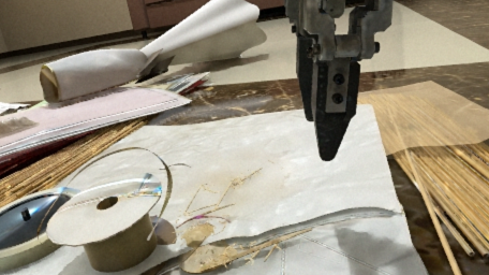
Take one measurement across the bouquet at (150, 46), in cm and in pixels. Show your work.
Physical size: about 56.5 cm
Endpoints: (39, 76), (257, 19)
Apparent size = sqrt((257 - 39)^2 + (76 - 19)^2) = 225 px
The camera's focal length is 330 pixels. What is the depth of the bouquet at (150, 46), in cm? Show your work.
Depth = focal length * physical size / apparent size = 330 * 56.5 / 225 = 82.9 cm
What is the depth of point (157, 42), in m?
0.866
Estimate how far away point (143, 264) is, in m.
0.220
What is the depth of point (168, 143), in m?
0.431
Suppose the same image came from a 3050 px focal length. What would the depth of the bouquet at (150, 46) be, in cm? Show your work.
Depth = focal length * physical size / apparent size = 3050 * 56.5 / 225 = 765.9 cm
